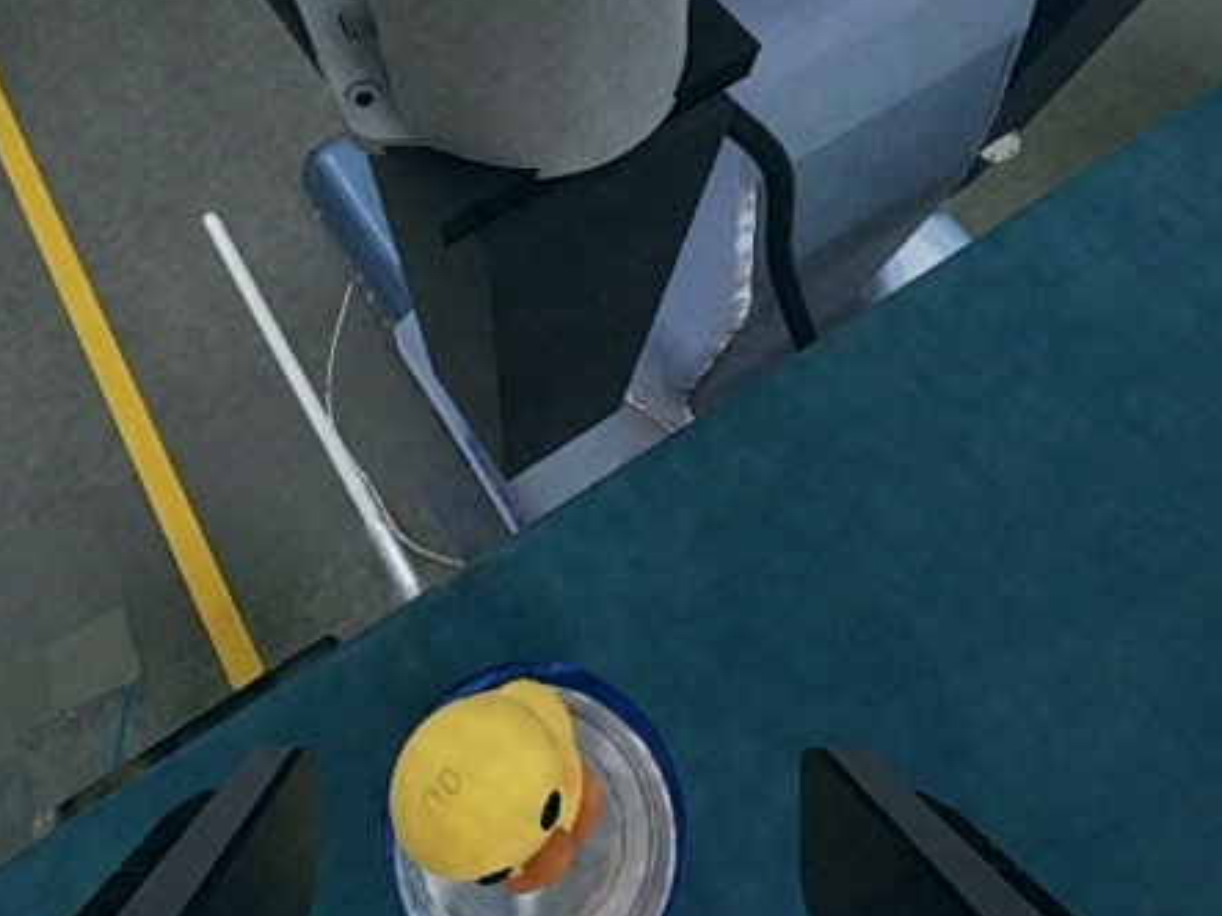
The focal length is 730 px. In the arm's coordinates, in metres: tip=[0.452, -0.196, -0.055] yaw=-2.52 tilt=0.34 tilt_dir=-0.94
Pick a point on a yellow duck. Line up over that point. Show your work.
Yellow duck: pixel (489, 762)
Spot straight below the gripper: (549, 787)
Offset right in the picture: about -0.009 m
Offset up in the picture: about 0.004 m
Picture right, in the arm's axes = (cos(yaw), sin(yaw)) = (cos(-2.52), sin(-2.52)) = (-0.813, -0.582)
Picture up, in the arm's axes = (-sin(yaw), cos(yaw)) = (0.582, -0.813)
Move = offset right * picture right + offset up * picture up = -0.009 * (-0.813, -0.582) + 0.004 * (0.582, -0.813) = (0.010, 0.002) m
New position = tip + move = (0.452, -0.196) + (0.010, 0.002) = (0.462, -0.194) m
Length of the move = sqrt(0.010^2 + 0.002^2) = 0.010 m
Lined up before moving (within 0.02 m)? 0.010 < 0.02, so yes
